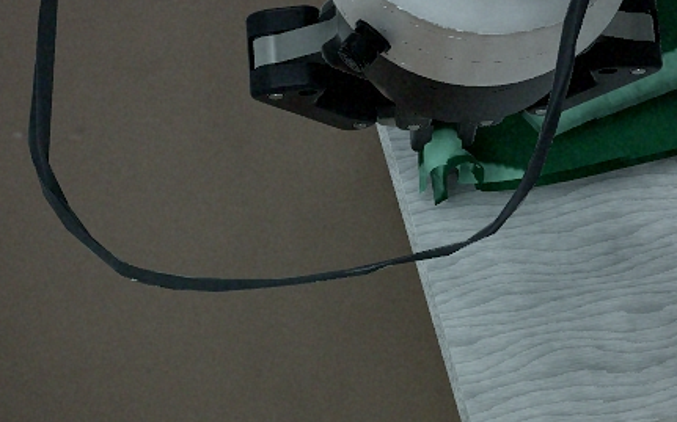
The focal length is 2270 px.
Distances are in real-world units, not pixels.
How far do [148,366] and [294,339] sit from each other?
0.057m

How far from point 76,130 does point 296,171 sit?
94 millimetres

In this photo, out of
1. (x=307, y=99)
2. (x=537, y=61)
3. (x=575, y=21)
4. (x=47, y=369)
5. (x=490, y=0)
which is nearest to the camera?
(x=575, y=21)

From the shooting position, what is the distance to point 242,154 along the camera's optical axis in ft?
3.036

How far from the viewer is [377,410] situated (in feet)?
2.792

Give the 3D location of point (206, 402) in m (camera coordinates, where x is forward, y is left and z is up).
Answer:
(0.856, 0.050, -0.072)

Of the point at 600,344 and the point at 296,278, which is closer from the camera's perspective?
the point at 296,278

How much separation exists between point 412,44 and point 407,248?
1.031 ft

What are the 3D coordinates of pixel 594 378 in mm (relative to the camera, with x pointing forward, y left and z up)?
(748, -85, -56)

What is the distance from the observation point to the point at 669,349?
2.473ft

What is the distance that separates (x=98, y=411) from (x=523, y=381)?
0.612 feet

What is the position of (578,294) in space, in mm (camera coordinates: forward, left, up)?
(768, -82, -28)

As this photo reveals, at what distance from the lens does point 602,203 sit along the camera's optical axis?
791mm

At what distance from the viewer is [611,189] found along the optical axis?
79.4cm

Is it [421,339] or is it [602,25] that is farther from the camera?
[421,339]

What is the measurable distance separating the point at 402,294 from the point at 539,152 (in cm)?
39.8

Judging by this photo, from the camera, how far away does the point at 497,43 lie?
571 mm

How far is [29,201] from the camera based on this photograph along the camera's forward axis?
0.915 metres

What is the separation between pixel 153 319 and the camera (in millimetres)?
879

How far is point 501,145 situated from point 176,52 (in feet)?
0.691

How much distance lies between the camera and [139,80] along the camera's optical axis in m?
0.951

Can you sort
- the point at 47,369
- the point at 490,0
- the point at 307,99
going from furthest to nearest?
the point at 47,369 > the point at 307,99 > the point at 490,0
